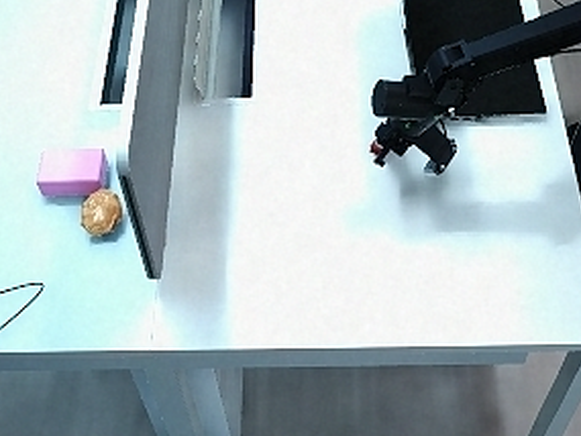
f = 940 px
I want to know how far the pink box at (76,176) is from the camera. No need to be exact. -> 1.6 metres
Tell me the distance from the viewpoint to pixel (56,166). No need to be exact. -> 1.6 metres
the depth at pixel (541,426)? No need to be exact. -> 1.8 metres
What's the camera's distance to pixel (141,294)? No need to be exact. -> 1.5 metres
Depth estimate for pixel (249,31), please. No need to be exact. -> 1.8 metres
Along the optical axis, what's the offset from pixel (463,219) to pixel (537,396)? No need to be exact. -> 0.6 metres
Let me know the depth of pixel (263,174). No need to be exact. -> 1.6 metres
